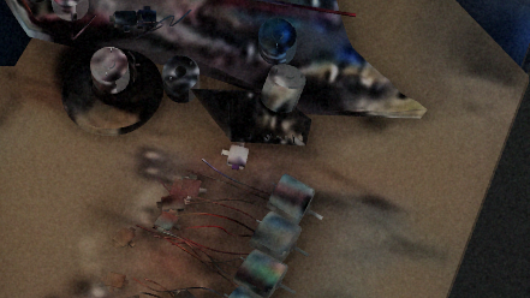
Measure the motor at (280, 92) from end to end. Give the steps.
Actual span ≈ 3.2 cm
Edge pixels: (274, 110), (291, 66)
Apparent span = √((291 − 274)² + (110 − 66)²) = 47 px
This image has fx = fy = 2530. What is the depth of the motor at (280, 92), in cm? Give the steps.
Distance from the camera = focal length × actual span / apparent span = 2530 × 3.2 / 47 = 172.3 cm
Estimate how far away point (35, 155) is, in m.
1.64
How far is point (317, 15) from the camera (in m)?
1.63
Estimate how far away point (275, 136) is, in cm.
161.3
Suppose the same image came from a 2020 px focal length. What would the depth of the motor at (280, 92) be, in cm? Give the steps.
Distance from the camera = focal length × actual span / apparent span = 2020 × 3.2 / 47 = 137.5 cm
